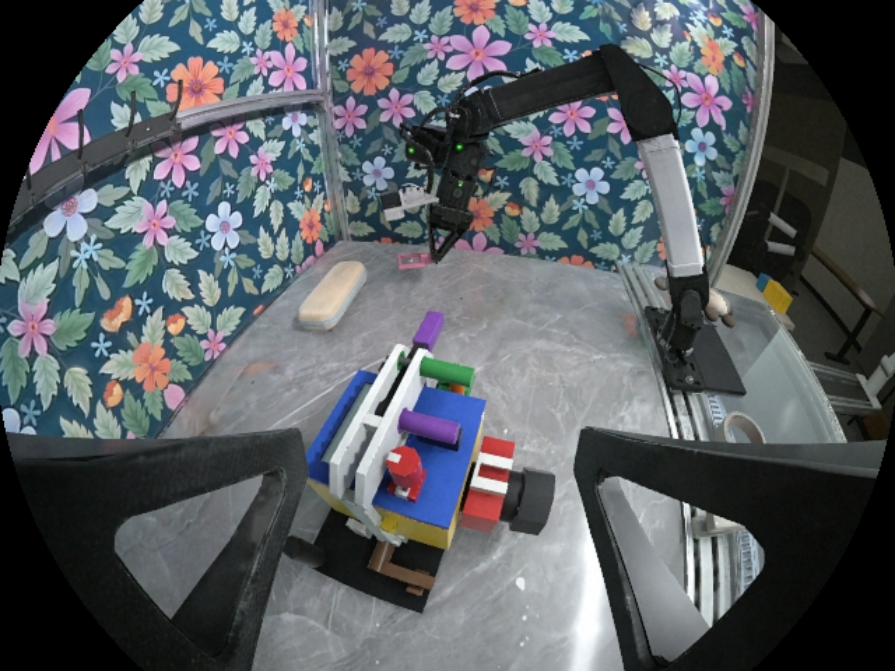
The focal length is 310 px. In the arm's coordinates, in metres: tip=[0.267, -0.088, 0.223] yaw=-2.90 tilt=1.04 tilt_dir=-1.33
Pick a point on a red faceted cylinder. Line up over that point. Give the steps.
Red faceted cylinder: at (410, 474)
Going straight down, the gripper lands at: (445, 565)
Offset right in the image ≈ -0.019 m
Offset up in the image ≈ 0.033 m
Image right, in the arm's axes = (cos(yaw), sin(yaw)) = (cos(-2.90), sin(-2.90)) = (-0.971, -0.239)
Image up, in the arm's axes = (-sin(yaw), cos(yaw)) = (0.239, -0.971)
Move = offset right × image right + offset up × image up = -0.019 × (-0.971, -0.239) + 0.033 × (0.239, -0.971) = (0.026, -0.028) m
Goal = tip + move = (0.267, -0.088) + (0.026, -0.028) = (0.293, -0.116) m
Length of the move = √(0.026² + (-0.028)²) = 0.038 m
Already lined up (within 0.02 m)? 0.038 ≥ 0.02, so no
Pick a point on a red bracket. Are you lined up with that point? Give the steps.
Red bracket: at (483, 484)
Going straight down, the gripper lands at: (445, 565)
Offset right in the image ≈ 0.027 m
Offset up in the image ≈ 0.045 m
Image right, in the arm's axes = (cos(yaw), sin(yaw)) = (cos(-2.90), sin(-2.90)) = (-0.971, -0.239)
Image up, in the arm's axes = (-sin(yaw), cos(yaw)) = (0.239, -0.971)
Move = offset right × image right + offset up × image up = 0.027 × (-0.971, -0.239) + 0.045 × (0.239, -0.971) = (-0.015, -0.050) m
Goal = tip + move = (0.267, -0.088) + (-0.015, -0.050) = (0.252, -0.138) m
Length of the move = √((-0.015)² + (-0.050)²) = 0.052 m
Lined up (within 0.02 m)? 0.052 ≥ 0.02, so no
